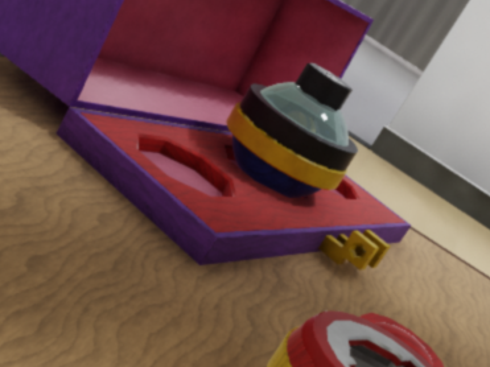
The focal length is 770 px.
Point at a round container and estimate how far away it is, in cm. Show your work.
Pixel: (252, 159)
Opposite edges: (230, 130), (324, 190)
Size in pixels = √((324 - 230)² + (190 - 130)²) = 112 px
True size ≈ 6.6 cm
Depth = focal length × true size / size in pixels = 770 × 6.6 / 112 = 45.4 cm
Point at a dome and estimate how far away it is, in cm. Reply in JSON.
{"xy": [278, 108], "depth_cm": 44.5}
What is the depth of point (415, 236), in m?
0.62
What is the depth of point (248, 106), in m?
0.45
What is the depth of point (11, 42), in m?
0.41
